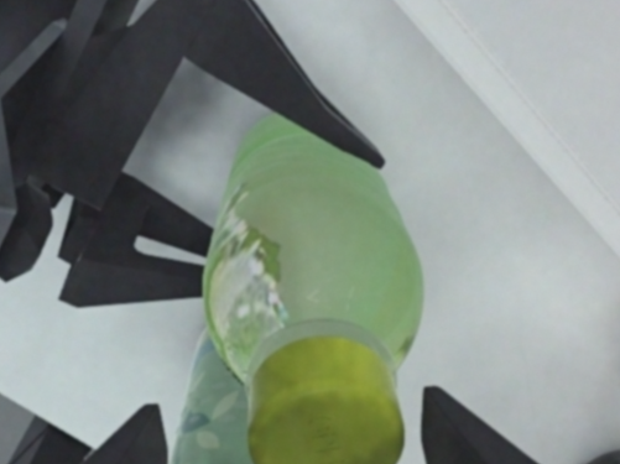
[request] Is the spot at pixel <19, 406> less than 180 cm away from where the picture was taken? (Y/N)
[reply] Y
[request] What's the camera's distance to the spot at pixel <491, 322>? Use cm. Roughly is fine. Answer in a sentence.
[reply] It's 28 cm away.
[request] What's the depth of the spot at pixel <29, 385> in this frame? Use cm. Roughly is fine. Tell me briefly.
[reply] 28 cm from the camera.
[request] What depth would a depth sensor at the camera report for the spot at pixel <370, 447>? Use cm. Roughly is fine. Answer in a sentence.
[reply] The spot at pixel <370, 447> sits about 10 cm away.
